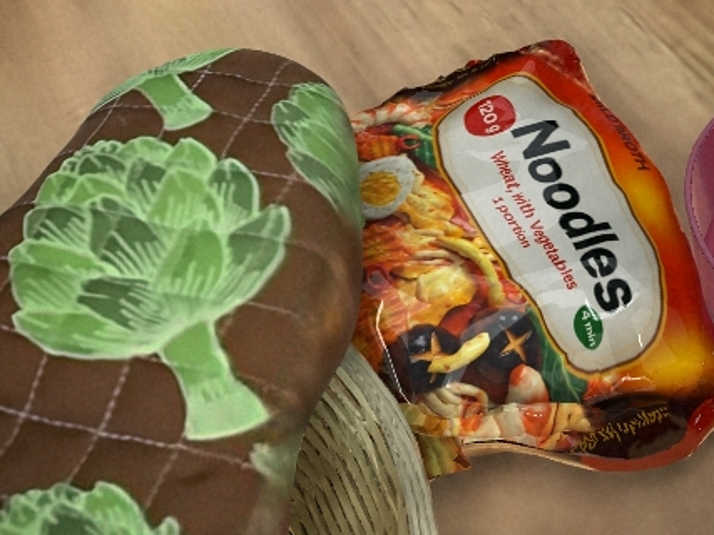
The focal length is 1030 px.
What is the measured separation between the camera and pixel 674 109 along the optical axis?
410 mm

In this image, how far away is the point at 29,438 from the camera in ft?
0.834

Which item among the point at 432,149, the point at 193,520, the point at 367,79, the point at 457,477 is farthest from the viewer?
the point at 367,79

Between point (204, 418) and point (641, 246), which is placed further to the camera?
point (641, 246)

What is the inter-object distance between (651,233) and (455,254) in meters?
0.062

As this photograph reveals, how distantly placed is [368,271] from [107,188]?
83mm

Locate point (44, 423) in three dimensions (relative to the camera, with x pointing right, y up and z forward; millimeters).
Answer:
(-77, -38, 256)

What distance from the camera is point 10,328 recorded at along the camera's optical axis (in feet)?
0.881

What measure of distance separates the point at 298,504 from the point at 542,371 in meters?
0.083

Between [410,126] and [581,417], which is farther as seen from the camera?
[410,126]

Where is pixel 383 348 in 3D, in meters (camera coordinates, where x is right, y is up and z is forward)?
(0.008, -0.024, 0.312)

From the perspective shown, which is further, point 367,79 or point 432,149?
point 367,79

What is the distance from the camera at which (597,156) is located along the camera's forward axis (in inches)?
13.51

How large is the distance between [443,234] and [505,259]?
0.070 feet

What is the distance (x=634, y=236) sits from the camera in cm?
32.1

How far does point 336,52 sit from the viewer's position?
44.4 cm

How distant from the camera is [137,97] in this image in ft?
1.055

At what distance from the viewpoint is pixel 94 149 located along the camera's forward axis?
1.000ft

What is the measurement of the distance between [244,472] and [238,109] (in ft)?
0.400

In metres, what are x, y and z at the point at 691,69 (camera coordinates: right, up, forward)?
(0.137, 0.081, 0.422)

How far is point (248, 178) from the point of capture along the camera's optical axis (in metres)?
0.292

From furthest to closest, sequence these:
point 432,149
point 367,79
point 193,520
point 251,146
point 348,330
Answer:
point 367,79 → point 432,149 → point 251,146 → point 348,330 → point 193,520

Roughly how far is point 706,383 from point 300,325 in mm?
127
